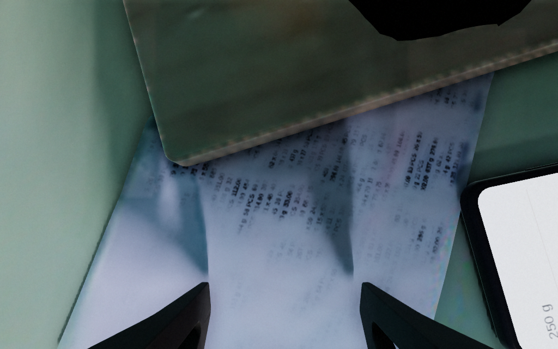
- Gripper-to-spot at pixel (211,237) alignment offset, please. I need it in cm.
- left: 3.3 centimeters, up: 1.6 centimeters
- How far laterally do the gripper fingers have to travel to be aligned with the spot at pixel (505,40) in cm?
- right: 9.4 centimeters
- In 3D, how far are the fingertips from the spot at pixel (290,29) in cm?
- about 11.1 centimeters
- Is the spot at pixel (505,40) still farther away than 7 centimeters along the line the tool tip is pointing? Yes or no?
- no
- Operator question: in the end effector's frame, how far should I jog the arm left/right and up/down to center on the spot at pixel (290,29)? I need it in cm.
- right: 0.2 centimeters, up: 10.4 centimeters
